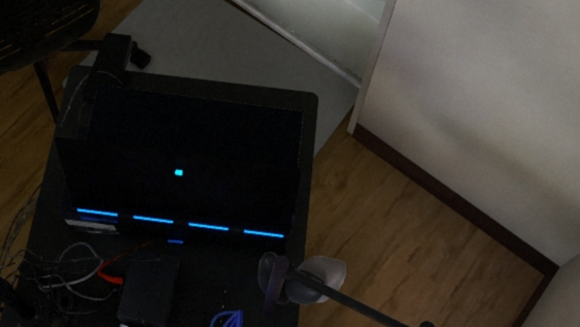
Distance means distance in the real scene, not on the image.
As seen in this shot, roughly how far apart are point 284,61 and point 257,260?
1.188m

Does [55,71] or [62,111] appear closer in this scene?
[62,111]

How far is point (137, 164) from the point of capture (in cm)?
141.0

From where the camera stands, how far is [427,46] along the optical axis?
6.471 feet

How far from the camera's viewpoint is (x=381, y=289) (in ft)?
7.847

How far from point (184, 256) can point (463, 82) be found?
0.864m

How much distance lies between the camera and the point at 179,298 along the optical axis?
160.5cm

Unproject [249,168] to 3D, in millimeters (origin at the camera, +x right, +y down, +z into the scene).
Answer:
(-74, 10, 1388)

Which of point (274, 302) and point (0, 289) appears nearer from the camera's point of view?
point (0, 289)

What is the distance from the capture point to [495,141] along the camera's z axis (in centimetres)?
209.0

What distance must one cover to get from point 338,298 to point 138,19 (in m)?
1.751

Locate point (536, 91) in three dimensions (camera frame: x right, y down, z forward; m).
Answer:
(0.591, -0.173, 1.824)

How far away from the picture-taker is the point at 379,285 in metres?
2.397

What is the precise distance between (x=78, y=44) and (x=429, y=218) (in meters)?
1.299

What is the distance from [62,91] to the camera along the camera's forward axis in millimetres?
2603

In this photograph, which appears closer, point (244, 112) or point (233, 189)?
point (233, 189)

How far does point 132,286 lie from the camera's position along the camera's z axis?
1.568 meters
